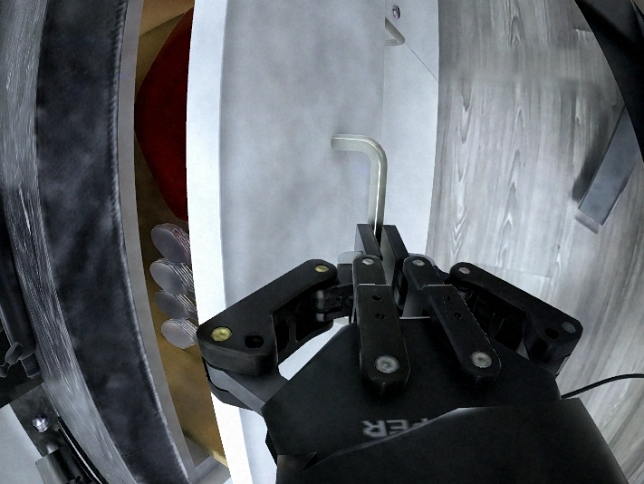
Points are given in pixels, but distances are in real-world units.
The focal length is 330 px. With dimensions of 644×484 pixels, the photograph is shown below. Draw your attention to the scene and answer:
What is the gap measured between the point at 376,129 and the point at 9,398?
60.5 cm

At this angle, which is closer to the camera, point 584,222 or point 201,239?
point 201,239

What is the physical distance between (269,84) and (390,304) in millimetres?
93

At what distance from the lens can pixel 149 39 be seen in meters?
0.261

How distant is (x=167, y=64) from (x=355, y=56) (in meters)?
0.170

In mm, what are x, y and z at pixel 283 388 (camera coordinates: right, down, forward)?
(-9, 35, 74)

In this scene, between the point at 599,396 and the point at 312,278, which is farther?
the point at 599,396

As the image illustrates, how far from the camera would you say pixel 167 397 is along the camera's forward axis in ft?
0.632

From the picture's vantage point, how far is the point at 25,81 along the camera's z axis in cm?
8.6

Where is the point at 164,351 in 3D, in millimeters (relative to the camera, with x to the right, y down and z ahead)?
(-183, 128, 338)

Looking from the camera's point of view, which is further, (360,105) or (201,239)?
(360,105)

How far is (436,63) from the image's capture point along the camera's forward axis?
2.083 ft

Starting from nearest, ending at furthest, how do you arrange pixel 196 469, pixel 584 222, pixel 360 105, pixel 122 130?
1. pixel 122 130
2. pixel 360 105
3. pixel 196 469
4. pixel 584 222

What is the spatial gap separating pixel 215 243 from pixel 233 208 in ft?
0.046

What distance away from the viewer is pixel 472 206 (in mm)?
800

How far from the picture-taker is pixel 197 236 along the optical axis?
11.8 centimetres

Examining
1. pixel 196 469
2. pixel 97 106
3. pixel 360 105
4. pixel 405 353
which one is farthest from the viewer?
pixel 196 469

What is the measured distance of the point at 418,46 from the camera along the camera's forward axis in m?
0.493

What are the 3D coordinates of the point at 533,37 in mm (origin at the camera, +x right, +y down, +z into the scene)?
(540, -515, 596)

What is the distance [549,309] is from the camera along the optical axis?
0.318 ft

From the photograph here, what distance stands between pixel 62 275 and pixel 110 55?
8.9cm

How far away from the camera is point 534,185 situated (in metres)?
0.701

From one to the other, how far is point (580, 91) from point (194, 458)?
100.1 centimetres
